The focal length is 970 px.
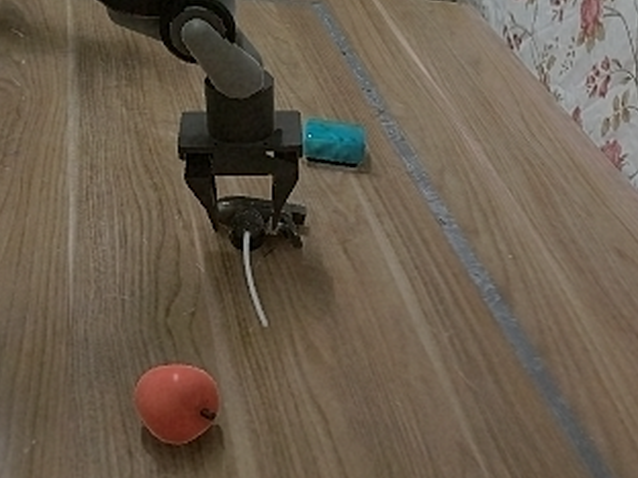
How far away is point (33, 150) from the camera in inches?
39.42

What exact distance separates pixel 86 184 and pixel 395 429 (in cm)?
40.9

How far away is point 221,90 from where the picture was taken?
78.8 centimetres

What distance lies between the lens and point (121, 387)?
73.9 cm

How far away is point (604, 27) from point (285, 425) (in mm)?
746

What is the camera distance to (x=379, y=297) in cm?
87.1

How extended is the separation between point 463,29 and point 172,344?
874mm

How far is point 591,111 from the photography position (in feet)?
4.020

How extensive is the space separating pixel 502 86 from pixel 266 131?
1.932 ft

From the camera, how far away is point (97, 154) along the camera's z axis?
1.011 m

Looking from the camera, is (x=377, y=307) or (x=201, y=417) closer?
(x=201, y=417)

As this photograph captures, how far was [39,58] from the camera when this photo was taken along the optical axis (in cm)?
117.6

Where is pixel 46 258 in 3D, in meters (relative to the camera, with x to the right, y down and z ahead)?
(-0.227, 0.016, 0.857)

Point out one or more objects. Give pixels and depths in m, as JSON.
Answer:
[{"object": "black spray nozzle", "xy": [250, 215], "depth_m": 0.895}, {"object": "small turquoise block", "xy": [344, 141], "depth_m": 1.042}]

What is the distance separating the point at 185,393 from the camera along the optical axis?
2.200ft

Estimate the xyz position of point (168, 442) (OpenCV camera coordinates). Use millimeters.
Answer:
(-100, 138, 684)
